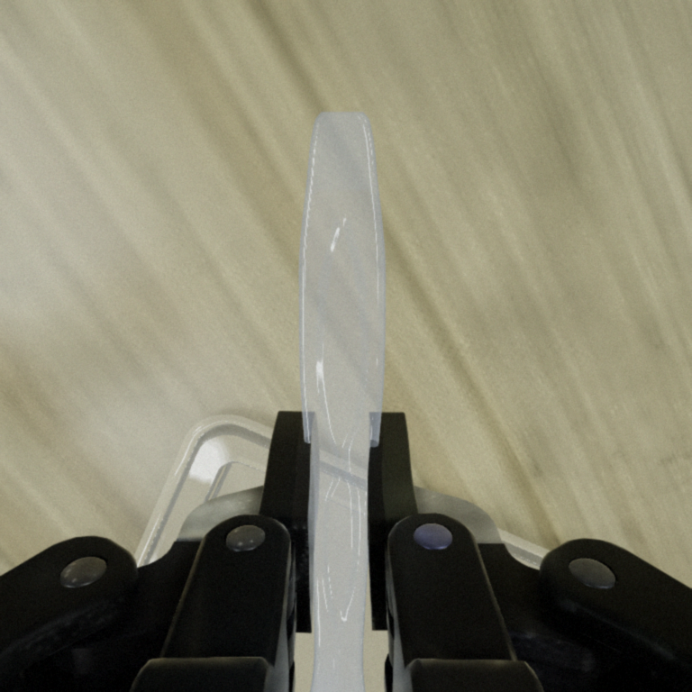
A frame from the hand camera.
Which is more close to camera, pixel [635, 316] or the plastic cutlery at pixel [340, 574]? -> the plastic cutlery at pixel [340, 574]
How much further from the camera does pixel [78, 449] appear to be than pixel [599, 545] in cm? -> approximately 13.0 centimeters
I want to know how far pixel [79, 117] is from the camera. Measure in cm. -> approximately 16.5 centimeters
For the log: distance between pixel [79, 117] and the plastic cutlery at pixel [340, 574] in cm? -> approximately 14.3 centimeters
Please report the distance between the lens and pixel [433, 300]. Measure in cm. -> approximately 18.0 centimeters
